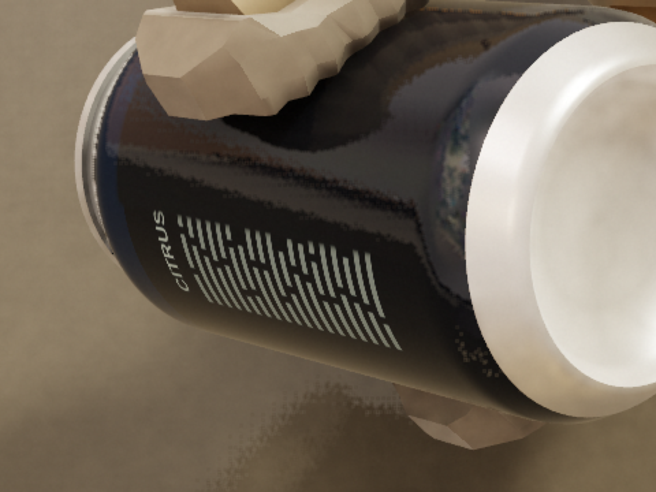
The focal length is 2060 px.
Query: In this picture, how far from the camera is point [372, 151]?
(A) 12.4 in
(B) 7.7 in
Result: (A) 12.4 in
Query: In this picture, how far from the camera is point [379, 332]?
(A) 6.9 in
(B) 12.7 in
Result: (B) 12.7 in
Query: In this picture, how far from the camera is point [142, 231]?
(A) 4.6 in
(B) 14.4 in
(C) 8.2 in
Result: (B) 14.4 in
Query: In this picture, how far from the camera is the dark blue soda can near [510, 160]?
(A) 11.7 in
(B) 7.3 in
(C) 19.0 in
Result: (A) 11.7 in
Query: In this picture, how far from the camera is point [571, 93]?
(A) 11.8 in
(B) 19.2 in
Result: (A) 11.8 in
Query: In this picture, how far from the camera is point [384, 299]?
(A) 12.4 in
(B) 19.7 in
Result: (A) 12.4 in
